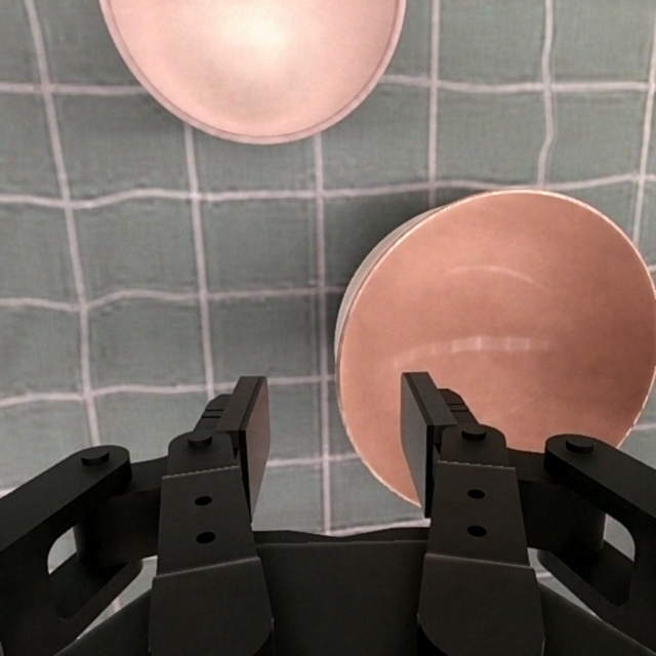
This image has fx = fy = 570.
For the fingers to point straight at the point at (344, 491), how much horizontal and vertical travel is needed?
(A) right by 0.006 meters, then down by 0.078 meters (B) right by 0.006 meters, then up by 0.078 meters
A
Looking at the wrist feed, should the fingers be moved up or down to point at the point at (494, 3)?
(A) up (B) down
A
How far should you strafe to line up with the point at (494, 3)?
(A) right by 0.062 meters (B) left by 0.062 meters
A
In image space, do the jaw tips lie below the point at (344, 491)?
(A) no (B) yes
A
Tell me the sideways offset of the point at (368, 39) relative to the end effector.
Right by 0.009 meters
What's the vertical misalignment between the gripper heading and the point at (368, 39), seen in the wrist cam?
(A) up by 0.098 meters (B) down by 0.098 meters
A
